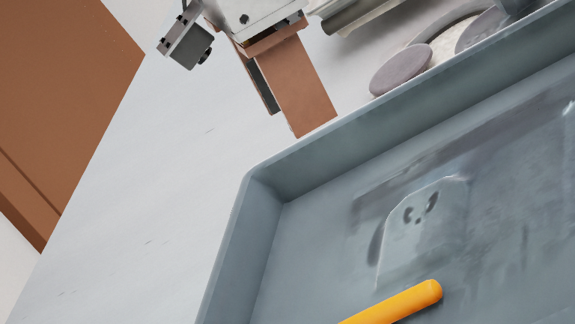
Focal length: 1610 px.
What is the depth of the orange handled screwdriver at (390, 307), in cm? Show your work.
True span ≈ 1.2 cm
Opposite edges: (386, 299), (397, 320)
Span in pixels = √((397 - 386)² + (320 - 299)²) = 24 px
Depth = focal length × true span / span in pixels = 1610 × 1.2 / 24 = 80.5 cm
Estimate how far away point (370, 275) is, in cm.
90.7
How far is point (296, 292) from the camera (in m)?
0.95
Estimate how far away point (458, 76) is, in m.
0.99
